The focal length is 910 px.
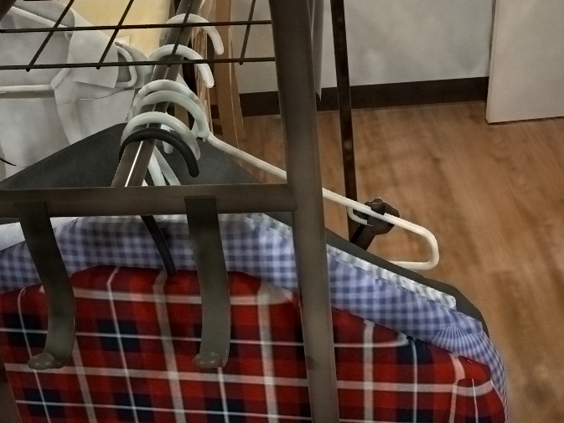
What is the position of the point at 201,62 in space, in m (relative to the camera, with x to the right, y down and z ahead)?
(-0.047, -0.086, 0.534)

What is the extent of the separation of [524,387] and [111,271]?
1928 millimetres

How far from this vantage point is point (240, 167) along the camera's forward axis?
730 mm

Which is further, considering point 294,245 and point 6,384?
point 6,384

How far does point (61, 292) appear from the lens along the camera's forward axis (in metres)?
0.556

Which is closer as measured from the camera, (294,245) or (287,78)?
(287,78)

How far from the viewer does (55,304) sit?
56.0 cm

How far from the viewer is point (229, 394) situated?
0.653m

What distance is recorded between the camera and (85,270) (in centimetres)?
62.8

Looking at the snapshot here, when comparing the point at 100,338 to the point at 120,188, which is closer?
the point at 120,188

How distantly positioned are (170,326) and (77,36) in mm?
612

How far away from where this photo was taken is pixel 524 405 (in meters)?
2.298

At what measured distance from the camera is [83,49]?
1138mm

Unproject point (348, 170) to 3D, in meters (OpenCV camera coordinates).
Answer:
(0.106, -0.066, 1.467)

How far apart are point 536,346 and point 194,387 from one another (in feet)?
6.529

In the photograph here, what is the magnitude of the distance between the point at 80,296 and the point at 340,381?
0.620 feet

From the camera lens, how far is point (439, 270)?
277.9 centimetres
